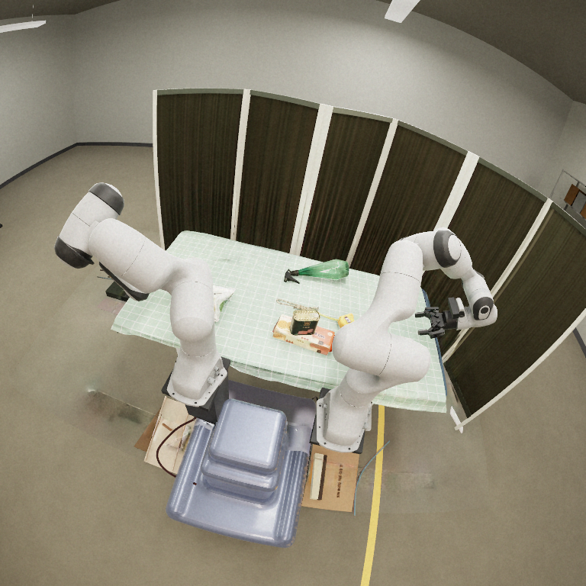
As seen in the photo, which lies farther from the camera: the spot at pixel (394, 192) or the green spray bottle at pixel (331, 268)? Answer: the spot at pixel (394, 192)
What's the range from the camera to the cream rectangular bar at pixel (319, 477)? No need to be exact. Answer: 4 ft
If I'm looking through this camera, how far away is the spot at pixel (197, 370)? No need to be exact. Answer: 3 ft
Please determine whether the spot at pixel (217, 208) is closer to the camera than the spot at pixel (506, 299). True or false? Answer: false
